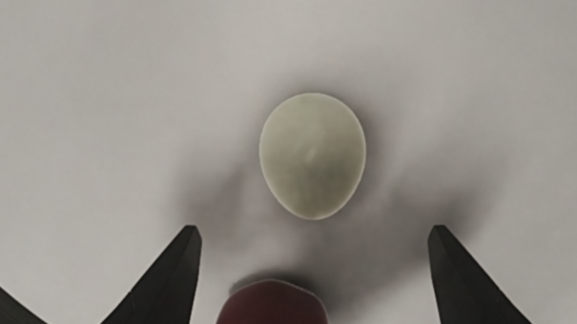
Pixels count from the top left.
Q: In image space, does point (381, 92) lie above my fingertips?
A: yes
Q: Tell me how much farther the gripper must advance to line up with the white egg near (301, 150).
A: around 26 mm
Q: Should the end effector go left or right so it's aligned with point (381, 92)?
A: right
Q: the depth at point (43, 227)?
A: around 198 mm
